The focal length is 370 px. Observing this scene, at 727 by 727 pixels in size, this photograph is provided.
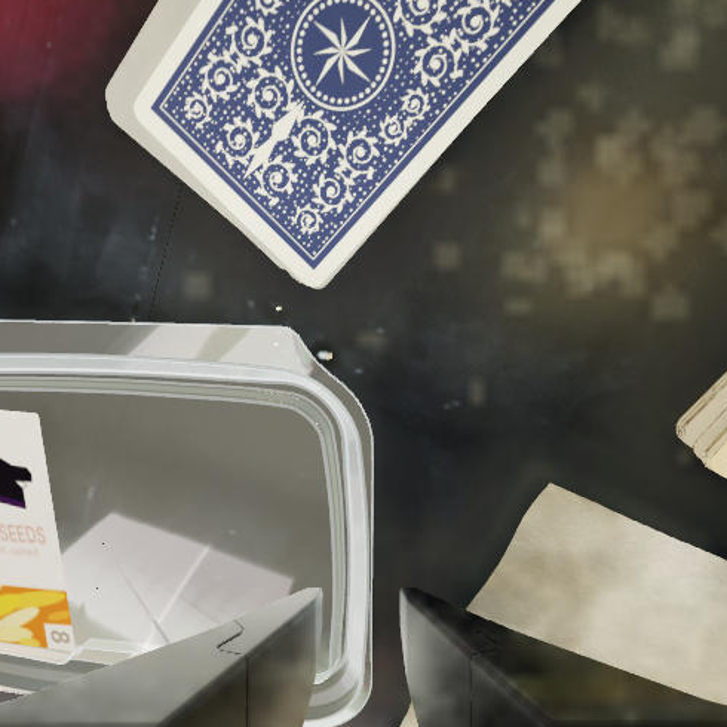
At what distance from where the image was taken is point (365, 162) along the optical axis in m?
0.088

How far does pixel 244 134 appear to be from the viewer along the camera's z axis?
8.9 cm

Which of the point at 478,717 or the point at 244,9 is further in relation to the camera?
the point at 244,9

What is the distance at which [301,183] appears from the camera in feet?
0.297

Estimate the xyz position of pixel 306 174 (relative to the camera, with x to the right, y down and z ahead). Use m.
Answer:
(-0.014, -0.046, 0.090)

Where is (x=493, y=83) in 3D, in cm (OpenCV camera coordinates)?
(2.9, -6.2, 8.2)

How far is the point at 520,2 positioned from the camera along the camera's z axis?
78mm

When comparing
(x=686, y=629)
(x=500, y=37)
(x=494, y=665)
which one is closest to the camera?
(x=494, y=665)

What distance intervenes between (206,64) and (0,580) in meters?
0.172

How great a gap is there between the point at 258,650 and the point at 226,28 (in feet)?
0.405

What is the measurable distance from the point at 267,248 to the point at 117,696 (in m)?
0.085

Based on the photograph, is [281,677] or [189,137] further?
[189,137]

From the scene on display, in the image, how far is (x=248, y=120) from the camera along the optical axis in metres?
0.089

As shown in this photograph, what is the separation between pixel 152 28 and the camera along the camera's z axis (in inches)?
3.44

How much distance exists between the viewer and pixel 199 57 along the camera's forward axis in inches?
3.41

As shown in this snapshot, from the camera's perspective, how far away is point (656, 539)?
3.84 inches

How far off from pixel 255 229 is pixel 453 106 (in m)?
0.054

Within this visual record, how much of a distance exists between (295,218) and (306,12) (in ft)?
0.143

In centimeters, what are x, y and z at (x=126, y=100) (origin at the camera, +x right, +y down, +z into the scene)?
(-5.8, -6.5, 9.1)

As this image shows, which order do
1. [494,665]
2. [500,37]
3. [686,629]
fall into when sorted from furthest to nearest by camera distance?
1. [686,629]
2. [500,37]
3. [494,665]

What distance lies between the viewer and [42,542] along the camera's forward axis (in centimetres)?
12.1

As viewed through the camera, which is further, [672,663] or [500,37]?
[672,663]

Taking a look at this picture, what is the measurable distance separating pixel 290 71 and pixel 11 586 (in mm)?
181
